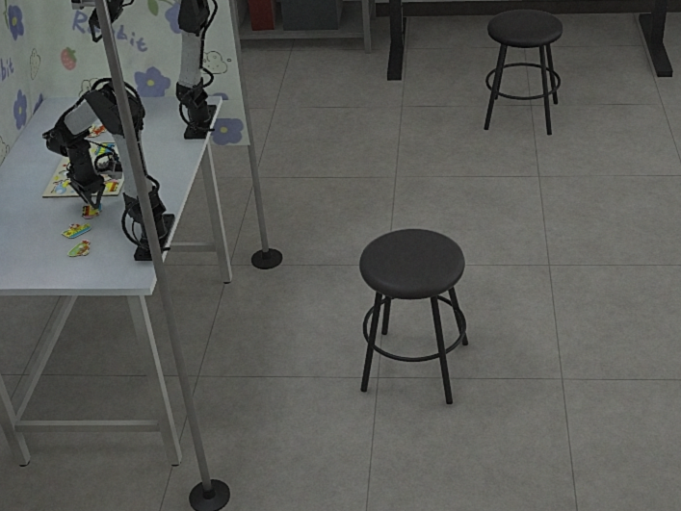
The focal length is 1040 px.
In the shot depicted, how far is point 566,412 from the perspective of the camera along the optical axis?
3229 millimetres

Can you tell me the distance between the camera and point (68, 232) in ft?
9.50

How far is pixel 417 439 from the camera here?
10.458ft

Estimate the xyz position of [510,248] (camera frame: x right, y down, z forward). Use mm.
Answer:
(647, -25, 3911)

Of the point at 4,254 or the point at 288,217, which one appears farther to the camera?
the point at 288,217

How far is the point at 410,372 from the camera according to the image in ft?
11.22

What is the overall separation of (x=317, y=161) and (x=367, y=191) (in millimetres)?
330

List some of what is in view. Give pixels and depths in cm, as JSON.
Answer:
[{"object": "stool", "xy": [420, 264], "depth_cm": 312.2}]

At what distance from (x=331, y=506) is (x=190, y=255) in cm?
136.1

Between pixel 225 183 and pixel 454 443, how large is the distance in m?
1.74

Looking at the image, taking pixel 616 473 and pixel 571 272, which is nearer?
pixel 616 473

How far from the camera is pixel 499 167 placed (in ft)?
14.30

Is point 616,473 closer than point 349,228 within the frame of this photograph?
Yes

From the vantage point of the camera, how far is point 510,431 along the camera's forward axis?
10.445ft

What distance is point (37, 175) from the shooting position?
3.15m

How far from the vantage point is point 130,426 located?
3090mm

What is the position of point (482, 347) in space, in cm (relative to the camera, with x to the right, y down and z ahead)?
(47.8, 31.2, 349.0)

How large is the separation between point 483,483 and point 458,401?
33.8cm
